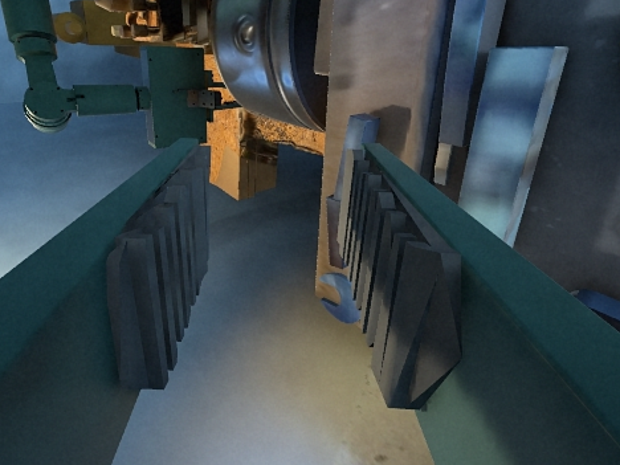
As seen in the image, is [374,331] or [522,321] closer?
[522,321]

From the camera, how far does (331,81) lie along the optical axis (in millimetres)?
244

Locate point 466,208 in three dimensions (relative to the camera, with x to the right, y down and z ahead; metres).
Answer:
(0.077, -0.015, 0.192)

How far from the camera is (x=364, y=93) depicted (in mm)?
230

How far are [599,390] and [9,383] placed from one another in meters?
0.04

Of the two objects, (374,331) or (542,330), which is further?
(374,331)

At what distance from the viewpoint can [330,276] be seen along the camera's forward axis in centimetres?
30.7

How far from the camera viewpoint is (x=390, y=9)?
0.654 ft

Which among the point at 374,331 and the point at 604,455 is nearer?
the point at 604,455

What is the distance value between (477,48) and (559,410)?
17.4 centimetres

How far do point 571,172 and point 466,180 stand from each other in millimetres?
42

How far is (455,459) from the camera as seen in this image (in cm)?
4.2

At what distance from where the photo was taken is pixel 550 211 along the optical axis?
189 mm

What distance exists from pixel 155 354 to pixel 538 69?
0.18m

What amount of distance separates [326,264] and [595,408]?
0.948 ft

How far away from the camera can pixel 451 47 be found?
6.55 inches

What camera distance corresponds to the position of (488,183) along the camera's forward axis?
0.594 feet

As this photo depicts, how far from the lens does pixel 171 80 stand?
471 millimetres

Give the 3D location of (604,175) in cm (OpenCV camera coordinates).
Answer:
(12.5, -2.8, 17.1)

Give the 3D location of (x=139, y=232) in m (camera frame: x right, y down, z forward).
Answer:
(-0.020, 0.000, 0.039)

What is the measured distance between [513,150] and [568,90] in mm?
35
